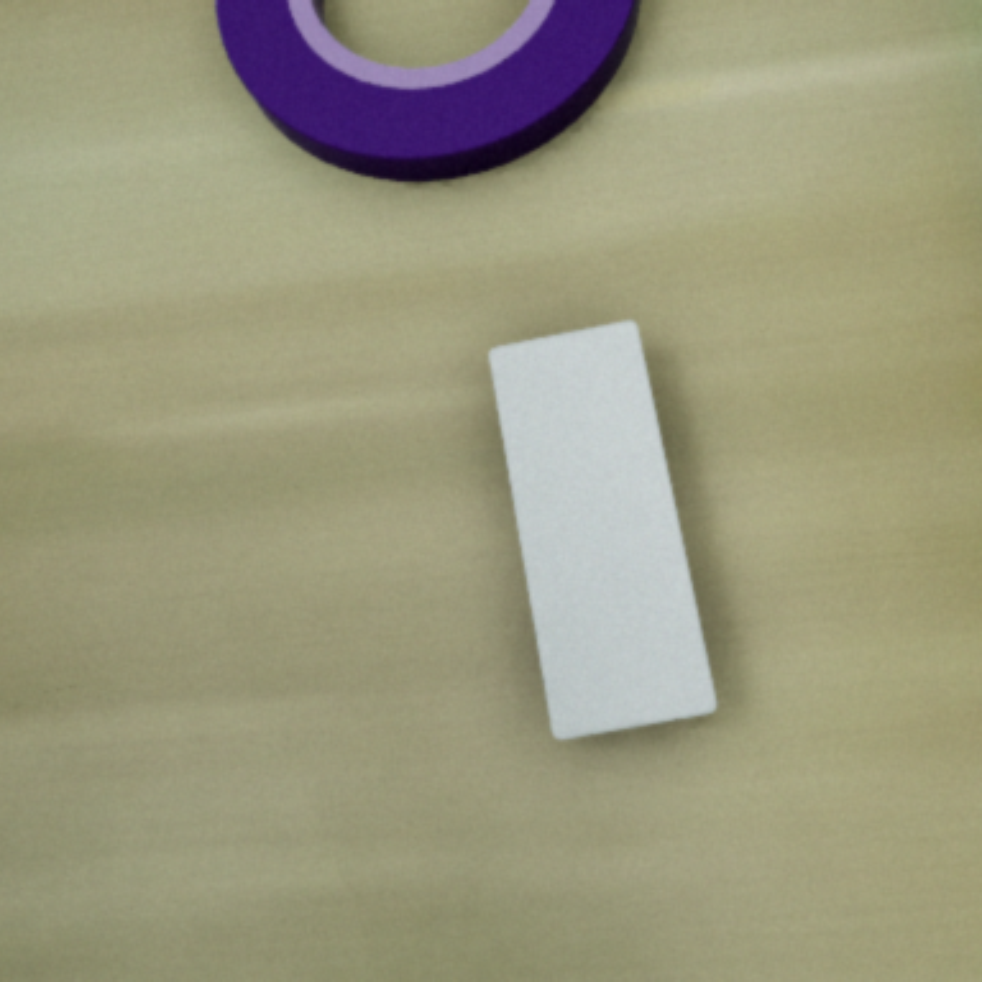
Prompt: What distance separates the white eraser at x=612, y=648 from the camera? A rough figure will do.
Response: 10 cm.

Prompt: What's the real length of the white eraser at x=612, y=648, longest dimension? A rough figure will do.
Response: 5 cm.

Prompt: Depth to the purple ribbon roll at x=315, y=80, please. A rough figure will do.
Response: 12 cm.

Prompt: To grasp the white eraser at x=612, y=648, what opening width is needed? A rough figure will do.
Response: 2 cm.

Prompt: Straight-line distance, the white eraser at x=612, y=648 to the purple ribbon roll at x=315, y=80? A rough figure will do.
Response: 10 cm.

